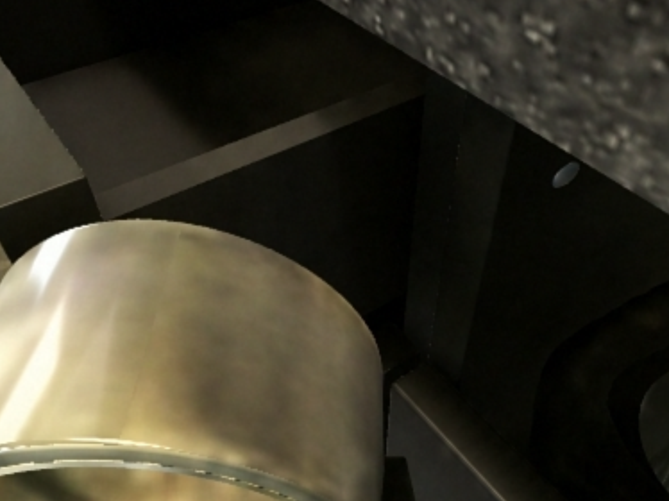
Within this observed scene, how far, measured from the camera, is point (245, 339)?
10.6cm

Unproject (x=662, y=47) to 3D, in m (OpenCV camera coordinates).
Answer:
(0.046, -0.028, 0.090)

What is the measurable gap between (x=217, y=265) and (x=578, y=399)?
197mm

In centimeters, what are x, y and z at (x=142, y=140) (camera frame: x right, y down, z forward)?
(-10.1, -5.6, 34.3)

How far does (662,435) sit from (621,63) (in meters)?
0.316

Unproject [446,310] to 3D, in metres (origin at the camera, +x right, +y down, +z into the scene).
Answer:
(0.042, 0.023, 0.234)

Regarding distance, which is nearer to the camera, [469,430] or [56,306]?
[56,306]

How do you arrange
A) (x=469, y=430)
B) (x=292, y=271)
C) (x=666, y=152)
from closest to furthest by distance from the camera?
(x=666, y=152), (x=292, y=271), (x=469, y=430)

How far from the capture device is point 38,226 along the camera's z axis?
132mm

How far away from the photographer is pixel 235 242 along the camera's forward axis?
0.121 m

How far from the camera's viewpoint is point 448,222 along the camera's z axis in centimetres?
21.2

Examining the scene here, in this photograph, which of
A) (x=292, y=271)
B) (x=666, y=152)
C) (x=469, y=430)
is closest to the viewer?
(x=666, y=152)

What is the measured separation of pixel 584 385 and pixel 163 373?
0.215m

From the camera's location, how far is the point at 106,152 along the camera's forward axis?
1.101 ft

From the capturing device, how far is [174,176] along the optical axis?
177 mm

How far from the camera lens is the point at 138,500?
15.6cm

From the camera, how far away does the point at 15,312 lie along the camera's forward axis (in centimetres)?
10.9

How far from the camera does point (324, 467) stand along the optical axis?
0.099 metres

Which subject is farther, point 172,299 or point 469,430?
point 469,430

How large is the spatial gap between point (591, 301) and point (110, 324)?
0.240 meters

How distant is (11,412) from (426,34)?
102 mm

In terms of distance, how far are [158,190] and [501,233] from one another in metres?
0.104
